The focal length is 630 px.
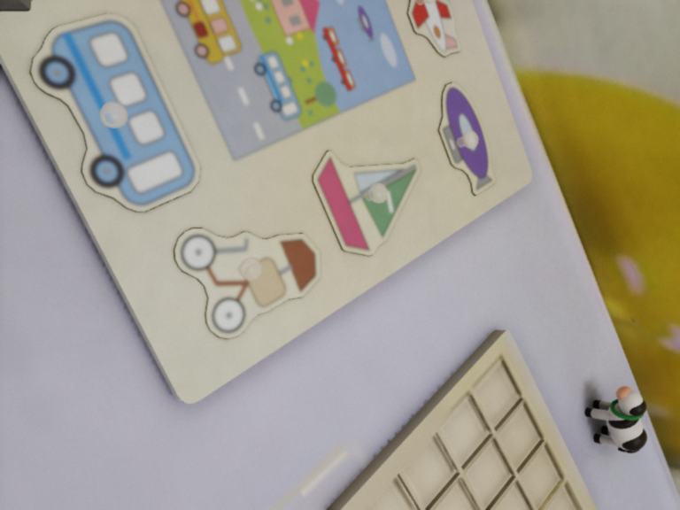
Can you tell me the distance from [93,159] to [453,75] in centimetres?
18.6

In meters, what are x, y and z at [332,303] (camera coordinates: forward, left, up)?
(0.273, 0.003, -0.021)

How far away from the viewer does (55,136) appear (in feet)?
0.704

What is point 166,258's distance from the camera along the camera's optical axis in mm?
234

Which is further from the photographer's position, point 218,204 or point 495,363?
point 495,363

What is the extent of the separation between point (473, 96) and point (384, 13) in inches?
2.57

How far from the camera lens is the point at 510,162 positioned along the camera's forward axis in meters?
0.341

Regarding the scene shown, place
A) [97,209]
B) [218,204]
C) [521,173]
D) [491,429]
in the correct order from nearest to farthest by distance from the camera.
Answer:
1. [97,209]
2. [218,204]
3. [491,429]
4. [521,173]

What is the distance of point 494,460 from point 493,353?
0.183 feet

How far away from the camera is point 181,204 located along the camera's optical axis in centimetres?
23.8

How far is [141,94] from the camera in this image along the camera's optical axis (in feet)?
0.758

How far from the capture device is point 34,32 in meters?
0.213

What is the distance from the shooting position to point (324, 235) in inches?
10.72

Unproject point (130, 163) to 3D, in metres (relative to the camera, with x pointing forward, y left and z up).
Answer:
(0.227, 0.076, 0.033)

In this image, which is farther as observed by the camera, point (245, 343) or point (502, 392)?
point (502, 392)

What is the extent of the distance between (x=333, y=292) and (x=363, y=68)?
0.344 ft

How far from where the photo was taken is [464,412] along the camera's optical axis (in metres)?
0.316
